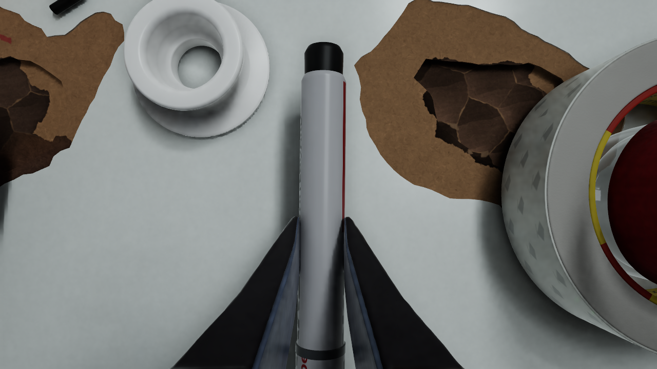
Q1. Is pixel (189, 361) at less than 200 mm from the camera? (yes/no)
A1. Yes

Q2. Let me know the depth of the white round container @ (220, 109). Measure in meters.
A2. In this image, the depth of the white round container @ (220, 109) is roughly 0.165 m.

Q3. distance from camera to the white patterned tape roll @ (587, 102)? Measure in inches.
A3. The z-distance from the camera to the white patterned tape roll @ (587, 102) is 5.3 in.

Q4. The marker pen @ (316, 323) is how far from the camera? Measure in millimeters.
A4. The camera is separated from the marker pen @ (316, 323) by 125 mm.

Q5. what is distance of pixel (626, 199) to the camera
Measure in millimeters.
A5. From where the picture was taken, pixel (626, 199) is about 129 mm away.

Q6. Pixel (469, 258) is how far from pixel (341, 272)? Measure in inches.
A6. Taking depth into account, pixel (341, 272) and pixel (469, 258) are 2.7 in apart.

